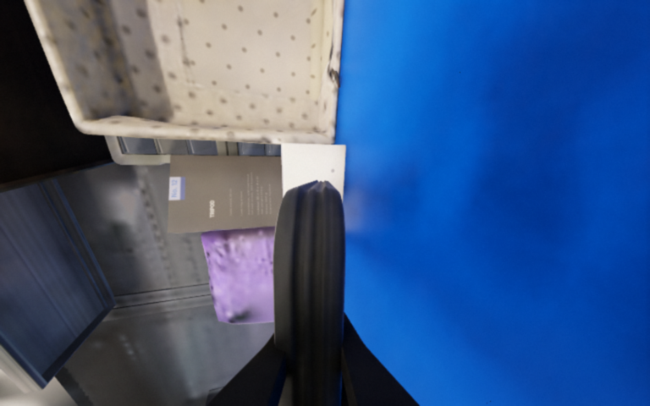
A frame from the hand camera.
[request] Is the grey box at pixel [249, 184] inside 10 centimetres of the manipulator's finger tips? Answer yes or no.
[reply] no
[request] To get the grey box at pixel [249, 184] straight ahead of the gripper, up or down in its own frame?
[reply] up
